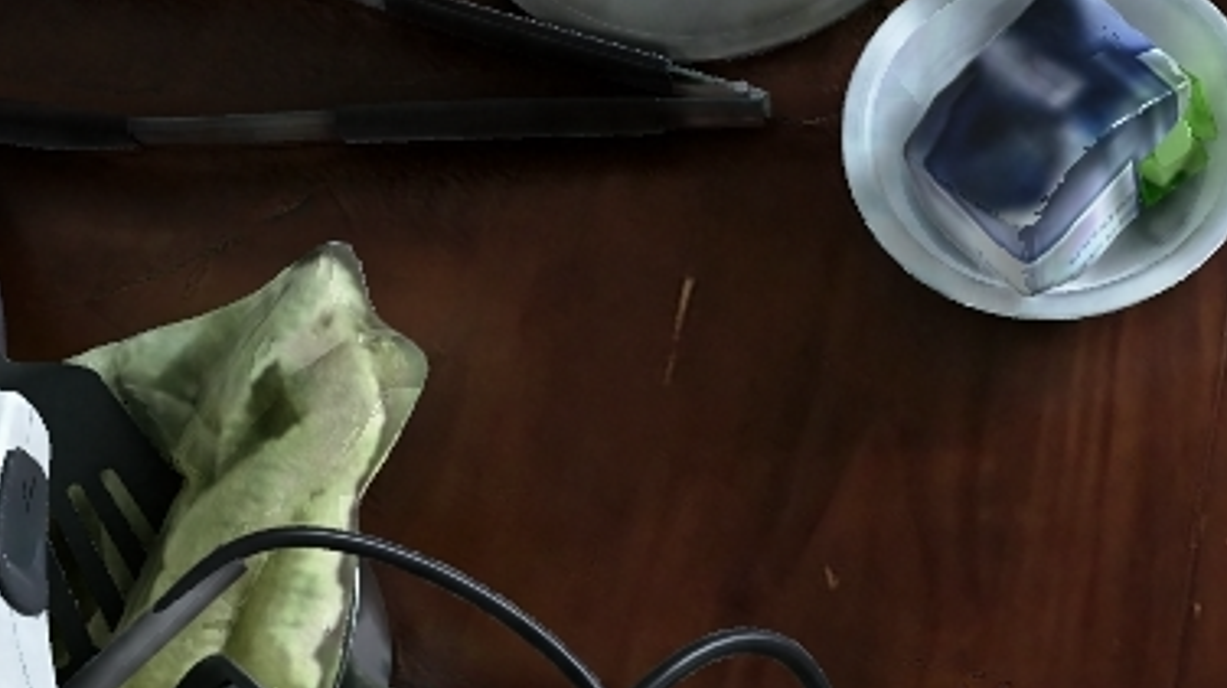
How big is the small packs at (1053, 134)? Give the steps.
Actual size ≈ 9.0 cm
Opposite edges: (956, 246), (1142, 34)
Size in the image = √((1142 - 956)² + (246 - 34)²) = 282 px
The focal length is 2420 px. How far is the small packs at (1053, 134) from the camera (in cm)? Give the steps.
Depth = focal length × actual size / size in the image = 2420 × 9.0 / 282 = 77.2 cm
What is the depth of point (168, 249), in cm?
85.4
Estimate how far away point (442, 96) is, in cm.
86.6
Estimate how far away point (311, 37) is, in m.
0.885
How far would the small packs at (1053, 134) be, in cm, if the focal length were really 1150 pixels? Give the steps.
Depth = focal length × actual size / size in the image = 1150 × 9.0 / 282 = 36.7 cm
